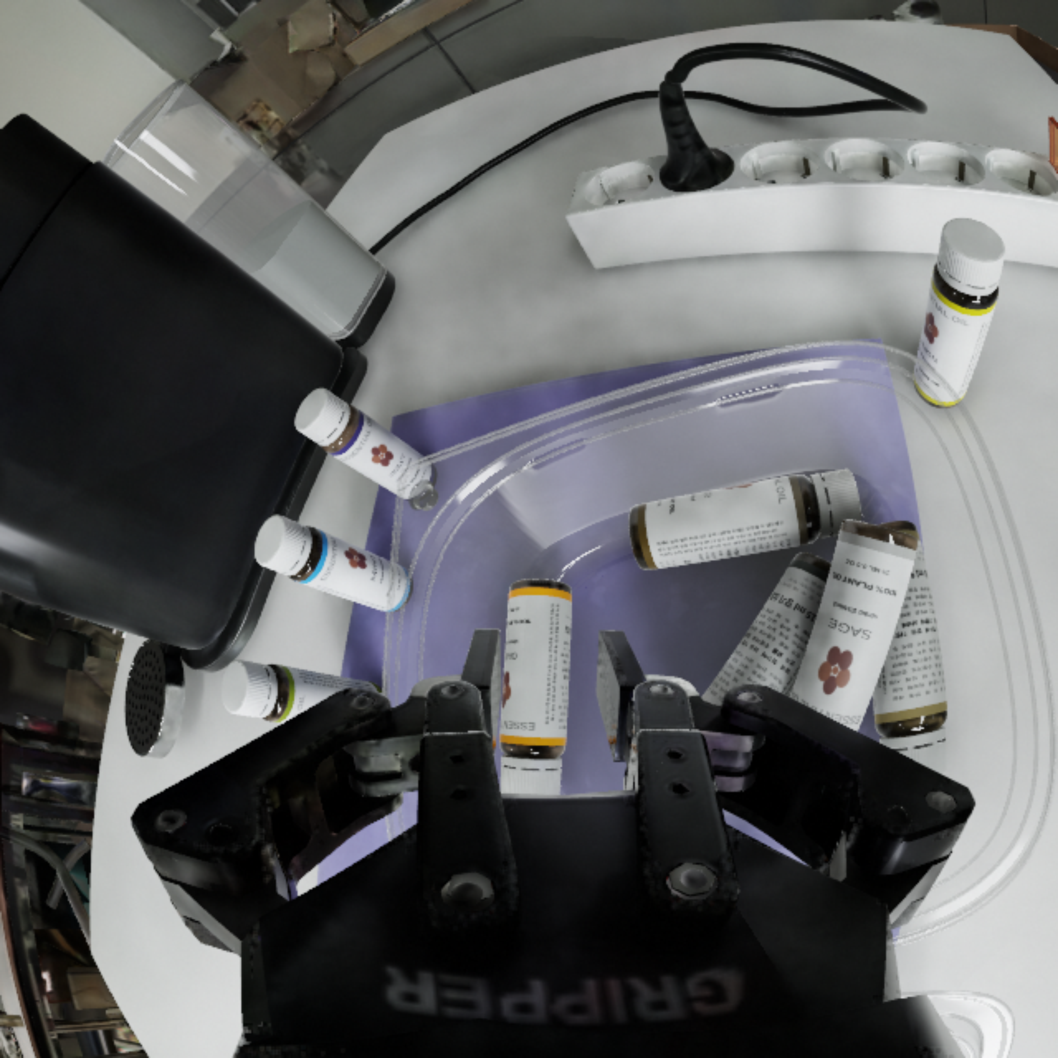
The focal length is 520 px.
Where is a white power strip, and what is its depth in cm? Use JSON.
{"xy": [795, 200], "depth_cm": 17.8}
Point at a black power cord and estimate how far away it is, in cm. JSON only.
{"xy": [693, 58], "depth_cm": 13.4}
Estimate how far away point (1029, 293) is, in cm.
14.0
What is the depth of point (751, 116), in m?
0.256
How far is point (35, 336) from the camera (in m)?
0.160
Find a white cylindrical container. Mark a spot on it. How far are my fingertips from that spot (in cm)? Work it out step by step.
Where the fingertips would meet: pixel (548, 660), depth ≈ 15.0 cm
White cylindrical container: pixel (528, 662), depth ≈ 17.2 cm
Forward = object depth − fingertip depth = 17.2 − 15.0 = 2.2 cm
Right of the fingertips ≈ -0.6 cm
Down from the fingertips ≈ 0.6 cm
Straight-line distance = √(forward² + right² + down²) = √(2.2² + (-0.6)² + 0.6²) = 2.4 cm
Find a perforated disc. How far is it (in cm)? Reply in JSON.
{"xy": [146, 726], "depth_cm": 28.0}
